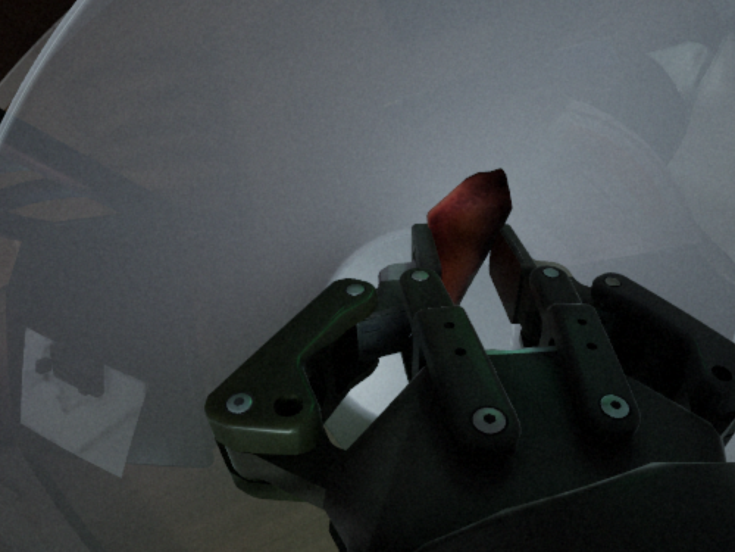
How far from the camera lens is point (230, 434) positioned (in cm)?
8.1

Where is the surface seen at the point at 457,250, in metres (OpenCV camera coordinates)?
(0.034, -0.009, 0.167)

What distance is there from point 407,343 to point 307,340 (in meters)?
0.037

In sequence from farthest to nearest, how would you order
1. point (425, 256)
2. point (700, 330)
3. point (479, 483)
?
1. point (425, 256)
2. point (700, 330)
3. point (479, 483)

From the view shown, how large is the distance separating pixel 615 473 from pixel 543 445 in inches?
0.58

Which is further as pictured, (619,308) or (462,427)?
(619,308)

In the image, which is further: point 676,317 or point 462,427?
point 676,317

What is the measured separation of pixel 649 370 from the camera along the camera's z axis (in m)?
0.108

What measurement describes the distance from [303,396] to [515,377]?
1.75 inches

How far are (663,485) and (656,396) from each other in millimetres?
55

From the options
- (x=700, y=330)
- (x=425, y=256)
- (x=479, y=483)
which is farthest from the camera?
(x=425, y=256)

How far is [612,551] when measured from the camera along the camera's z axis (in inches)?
1.28

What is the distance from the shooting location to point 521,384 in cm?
8.9

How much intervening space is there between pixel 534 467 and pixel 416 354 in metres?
0.043

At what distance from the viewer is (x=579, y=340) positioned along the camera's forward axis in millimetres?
91

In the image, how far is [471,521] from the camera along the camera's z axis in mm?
62

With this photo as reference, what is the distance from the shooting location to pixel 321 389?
110mm

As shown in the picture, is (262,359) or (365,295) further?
(365,295)

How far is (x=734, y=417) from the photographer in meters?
0.079

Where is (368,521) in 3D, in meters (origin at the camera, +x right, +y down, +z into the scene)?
(0.000, 0.038, 0.064)

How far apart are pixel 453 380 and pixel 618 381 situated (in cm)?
3.4

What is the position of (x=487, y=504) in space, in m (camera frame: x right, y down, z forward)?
(0.019, 0.037, 0.065)

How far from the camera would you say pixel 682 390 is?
9.2 cm
